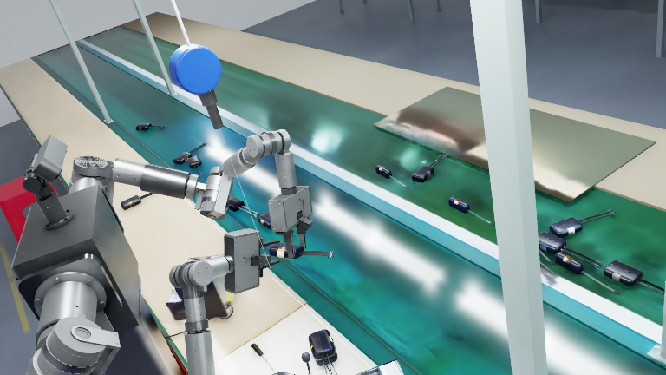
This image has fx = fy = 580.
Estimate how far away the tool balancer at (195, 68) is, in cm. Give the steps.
Physical size ~ 7.2 cm
Endpoints: (169, 60), (220, 77)
Size in pixels = sqrt((220 - 169)**2 + (77 - 60)**2) = 54 px
Distance = focal length * physical size / size in pixels = 580 * 7.2 / 54 = 77.3 cm
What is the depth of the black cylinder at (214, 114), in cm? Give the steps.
Physical size ~ 6.1 cm
Endpoints: (206, 92), (220, 129)
Size in pixels = sqrt((220 - 206)**2 + (129 - 92)**2) = 40 px
Distance = focal length * physical size / size in pixels = 580 * 6.1 / 40 = 88.5 cm
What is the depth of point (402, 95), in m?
3.020
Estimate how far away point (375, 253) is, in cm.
196.4
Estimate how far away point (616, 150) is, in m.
2.118
